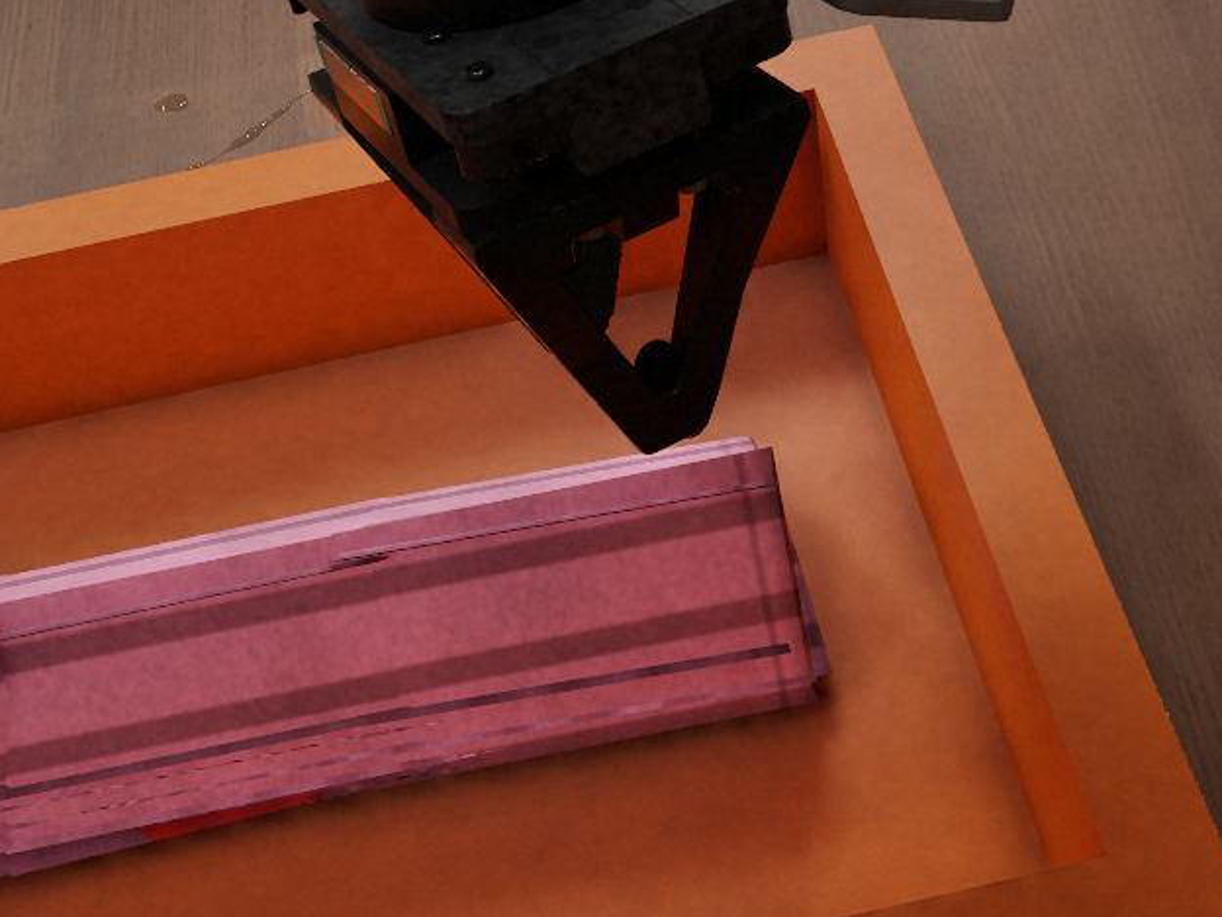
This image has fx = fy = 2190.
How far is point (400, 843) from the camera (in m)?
0.515
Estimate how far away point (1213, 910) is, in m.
0.412
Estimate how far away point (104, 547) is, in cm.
59.1
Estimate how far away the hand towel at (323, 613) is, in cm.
54.8
